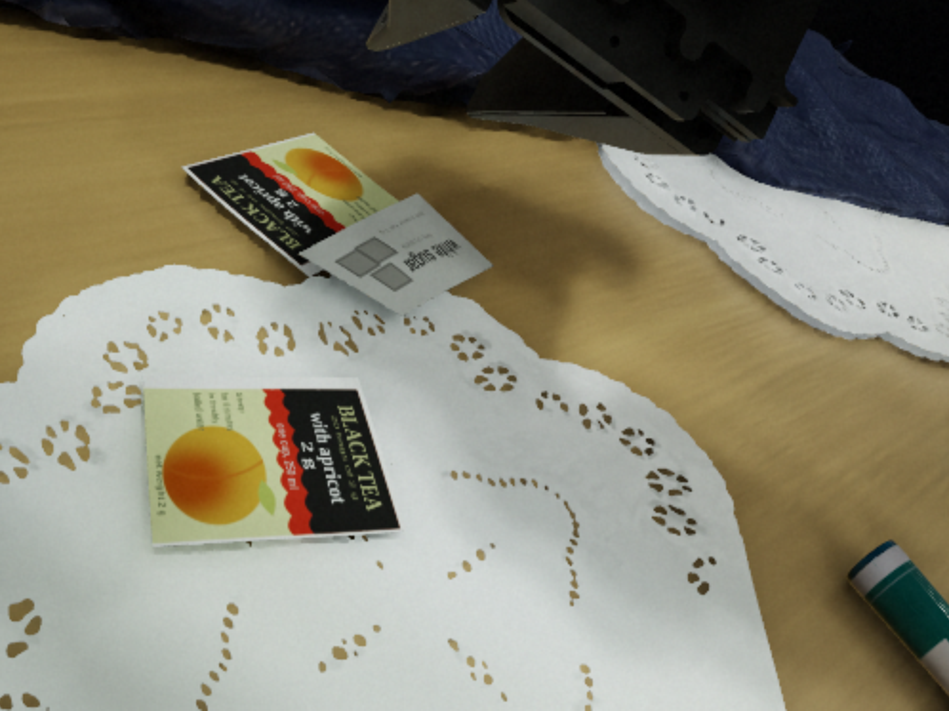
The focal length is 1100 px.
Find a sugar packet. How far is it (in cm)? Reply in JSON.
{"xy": [382, 244], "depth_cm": 36.6}
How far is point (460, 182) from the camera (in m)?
0.432
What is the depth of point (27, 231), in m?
0.313
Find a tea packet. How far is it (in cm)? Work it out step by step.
Position in the image: (235, 481)
Endpoints: (146, 462), (380, 447)
Span in pixels = √((380 - 146)² + (462 - 447)²) = 234 px
Real span ≈ 6.2 cm
Distance = focal length · real span / span in pixels = 1100 · 6.2 / 234 = 29.1 cm
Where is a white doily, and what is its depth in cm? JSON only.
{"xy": [925, 244], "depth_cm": 58.6}
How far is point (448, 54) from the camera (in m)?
0.434
